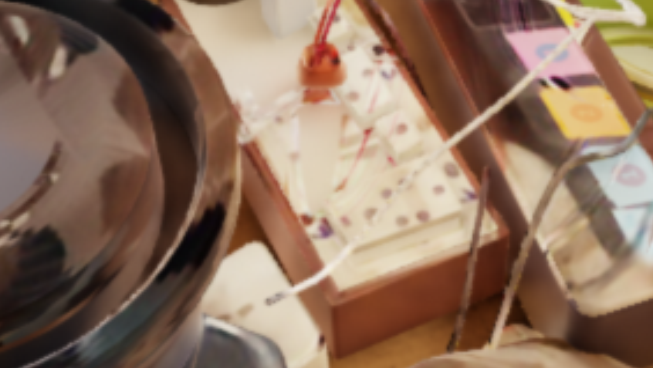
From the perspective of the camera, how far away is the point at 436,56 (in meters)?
0.704

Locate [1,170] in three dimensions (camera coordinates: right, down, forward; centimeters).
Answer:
(-11.2, -0.5, 49.5)

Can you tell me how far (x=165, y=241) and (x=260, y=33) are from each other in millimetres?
222

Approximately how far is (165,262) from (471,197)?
8.34 inches

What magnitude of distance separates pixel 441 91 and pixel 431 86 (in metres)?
0.016

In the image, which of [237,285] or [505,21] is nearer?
[237,285]

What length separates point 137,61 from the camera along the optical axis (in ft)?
1.870

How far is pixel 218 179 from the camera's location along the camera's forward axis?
1.659 feet

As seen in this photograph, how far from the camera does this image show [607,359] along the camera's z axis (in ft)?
2.040

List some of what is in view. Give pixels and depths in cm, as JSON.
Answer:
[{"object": "white cable", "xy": [357, 239], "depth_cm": 57.0}]

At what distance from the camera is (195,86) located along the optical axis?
1.747 ft

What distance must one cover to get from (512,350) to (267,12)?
0.735ft

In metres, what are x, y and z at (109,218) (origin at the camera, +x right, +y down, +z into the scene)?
(-0.074, 0.012, 0.488)

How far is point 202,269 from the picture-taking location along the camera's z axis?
489 mm

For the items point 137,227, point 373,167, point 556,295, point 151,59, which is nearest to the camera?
point 137,227

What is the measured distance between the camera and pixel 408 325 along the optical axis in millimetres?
667

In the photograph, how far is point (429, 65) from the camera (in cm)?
72.3

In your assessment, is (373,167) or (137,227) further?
(373,167)
